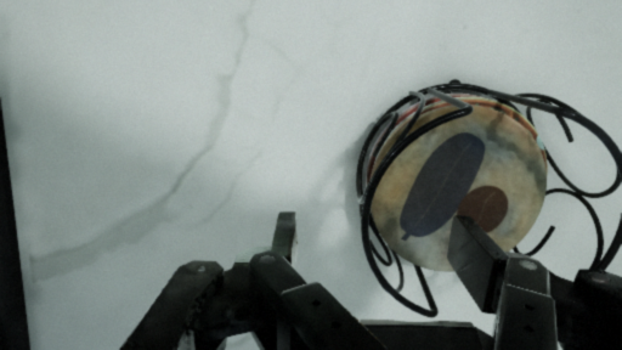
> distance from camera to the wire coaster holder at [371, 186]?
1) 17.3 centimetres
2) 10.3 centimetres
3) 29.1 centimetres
1
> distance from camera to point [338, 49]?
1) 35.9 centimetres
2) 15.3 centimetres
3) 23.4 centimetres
3
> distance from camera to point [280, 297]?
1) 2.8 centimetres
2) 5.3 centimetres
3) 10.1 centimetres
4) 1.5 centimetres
3
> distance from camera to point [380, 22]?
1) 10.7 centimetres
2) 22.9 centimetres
2
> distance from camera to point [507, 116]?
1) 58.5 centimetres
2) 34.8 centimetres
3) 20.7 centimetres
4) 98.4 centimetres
3
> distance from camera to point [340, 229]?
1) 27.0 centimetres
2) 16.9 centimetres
1
